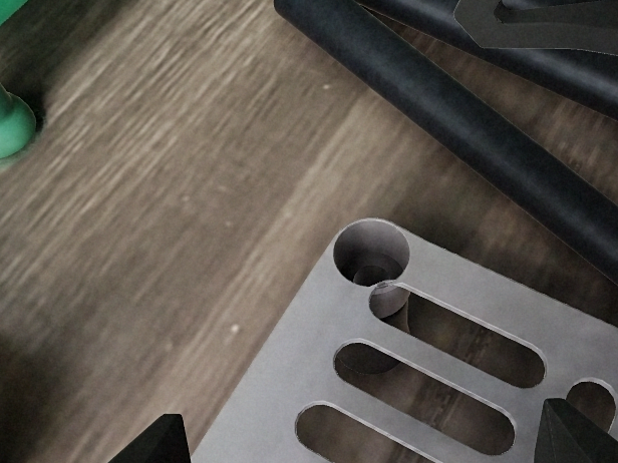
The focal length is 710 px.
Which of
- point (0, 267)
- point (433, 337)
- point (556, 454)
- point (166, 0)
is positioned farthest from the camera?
point (166, 0)

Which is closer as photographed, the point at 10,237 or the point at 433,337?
the point at 433,337

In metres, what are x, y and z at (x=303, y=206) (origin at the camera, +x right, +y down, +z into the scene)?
(-0.002, -0.009, 0.281)

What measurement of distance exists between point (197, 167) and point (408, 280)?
0.13 meters

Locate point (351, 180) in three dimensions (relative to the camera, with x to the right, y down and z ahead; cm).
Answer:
(1.7, -2.0, 28.6)

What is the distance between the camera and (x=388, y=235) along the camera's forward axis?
207mm

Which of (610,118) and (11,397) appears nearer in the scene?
(11,397)

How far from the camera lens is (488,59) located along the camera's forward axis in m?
0.30

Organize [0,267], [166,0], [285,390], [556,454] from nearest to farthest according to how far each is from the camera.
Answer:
[556,454] → [285,390] → [0,267] → [166,0]

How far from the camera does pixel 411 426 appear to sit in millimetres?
171

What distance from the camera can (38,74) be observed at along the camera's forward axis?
0.33 metres

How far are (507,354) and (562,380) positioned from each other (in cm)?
6.9

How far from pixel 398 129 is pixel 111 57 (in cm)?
13.5

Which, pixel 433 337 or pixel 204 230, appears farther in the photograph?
pixel 204 230

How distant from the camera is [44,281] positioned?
27.3 cm

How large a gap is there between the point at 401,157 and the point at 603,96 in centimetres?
8.2

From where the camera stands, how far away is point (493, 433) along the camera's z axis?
9.01 inches

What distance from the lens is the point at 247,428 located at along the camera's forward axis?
6.85 inches

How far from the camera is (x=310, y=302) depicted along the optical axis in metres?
0.19

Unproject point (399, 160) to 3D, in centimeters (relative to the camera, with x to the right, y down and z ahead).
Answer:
(3.7, -2.8, 28.9)

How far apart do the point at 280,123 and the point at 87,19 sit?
0.372ft

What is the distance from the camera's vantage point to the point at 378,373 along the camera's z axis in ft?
0.79

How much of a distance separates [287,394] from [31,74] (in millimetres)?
222
